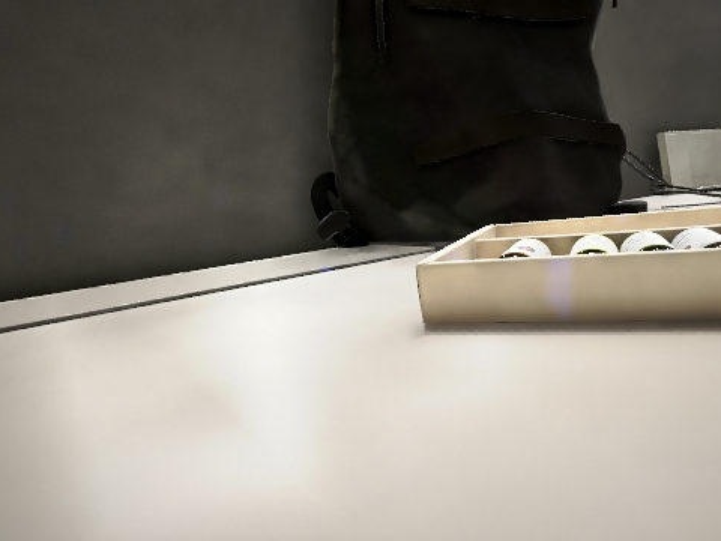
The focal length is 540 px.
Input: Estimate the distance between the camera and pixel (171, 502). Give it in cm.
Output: 11.6 centimeters.
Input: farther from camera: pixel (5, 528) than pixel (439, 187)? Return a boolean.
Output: False
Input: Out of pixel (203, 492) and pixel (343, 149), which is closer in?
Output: Pixel (203, 492).
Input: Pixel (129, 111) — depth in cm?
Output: 53.9 centimeters.
